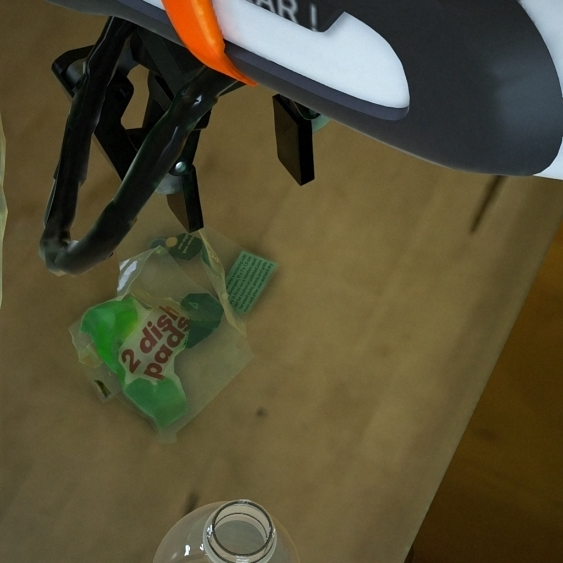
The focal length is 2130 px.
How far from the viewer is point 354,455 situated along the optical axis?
1.07 m

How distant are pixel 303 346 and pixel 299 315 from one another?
18 millimetres

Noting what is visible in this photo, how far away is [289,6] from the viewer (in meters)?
0.52

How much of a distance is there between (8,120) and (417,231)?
226mm

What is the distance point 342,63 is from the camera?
0.52 meters

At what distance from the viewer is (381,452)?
106.8 cm

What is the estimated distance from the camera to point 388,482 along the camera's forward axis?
1.06m

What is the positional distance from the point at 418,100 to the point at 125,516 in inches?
22.25

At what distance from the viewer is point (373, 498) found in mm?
1055

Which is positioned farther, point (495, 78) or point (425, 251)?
point (425, 251)

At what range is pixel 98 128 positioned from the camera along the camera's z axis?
831 mm

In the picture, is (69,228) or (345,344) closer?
(69,228)

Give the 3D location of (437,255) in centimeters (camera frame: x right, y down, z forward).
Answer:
(8.3, -1.4, 112.9)

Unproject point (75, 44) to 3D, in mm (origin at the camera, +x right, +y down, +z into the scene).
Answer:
(-113, -130, 1165)

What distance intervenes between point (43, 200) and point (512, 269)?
0.824 feet

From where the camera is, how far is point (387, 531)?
1048 mm

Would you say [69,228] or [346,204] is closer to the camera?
[69,228]

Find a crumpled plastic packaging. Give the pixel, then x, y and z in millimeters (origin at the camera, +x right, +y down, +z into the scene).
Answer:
[204, 308], at (-39, 14, 1082)
